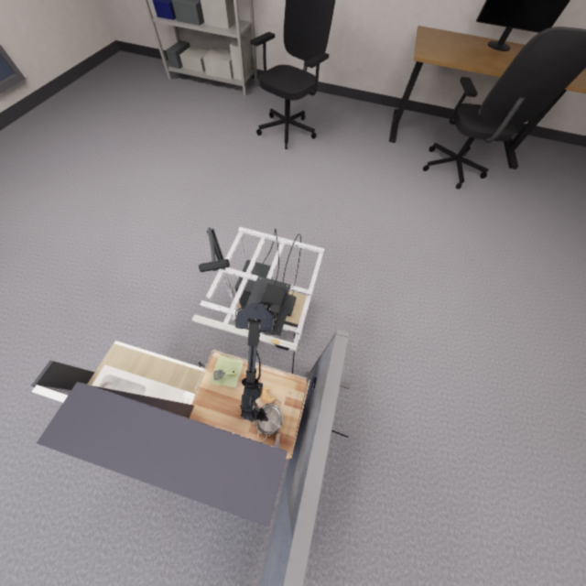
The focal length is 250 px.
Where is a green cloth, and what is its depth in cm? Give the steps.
Position in the image: (226, 363)
Endpoints: (214, 368), (239, 375)
Size in the image = sqrt((239 - 214)**2 + (375 - 368)**2) = 26 px
Actual size ~ 10.2 cm
Depth = focal length * actual size / size in the image = 250 * 10.2 / 26 = 98.1 cm
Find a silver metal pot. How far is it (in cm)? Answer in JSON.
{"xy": [277, 417], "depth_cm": 88.6}
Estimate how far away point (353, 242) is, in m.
2.053
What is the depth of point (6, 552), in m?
1.113
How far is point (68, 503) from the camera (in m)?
1.202
